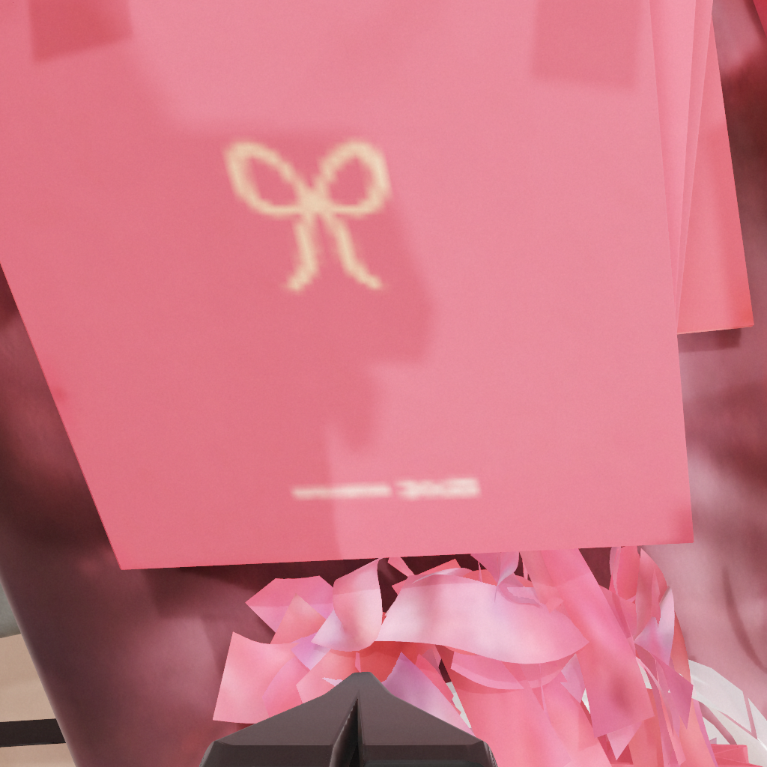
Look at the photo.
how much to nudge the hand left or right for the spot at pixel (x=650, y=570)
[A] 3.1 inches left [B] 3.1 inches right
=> B
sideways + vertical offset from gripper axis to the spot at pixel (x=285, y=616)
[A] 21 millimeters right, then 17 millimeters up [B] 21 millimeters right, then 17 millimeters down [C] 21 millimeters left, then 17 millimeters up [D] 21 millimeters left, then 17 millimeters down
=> C
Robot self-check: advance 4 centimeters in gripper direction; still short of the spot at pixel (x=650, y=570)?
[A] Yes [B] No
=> B
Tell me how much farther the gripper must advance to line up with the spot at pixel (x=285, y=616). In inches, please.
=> 0.3 inches
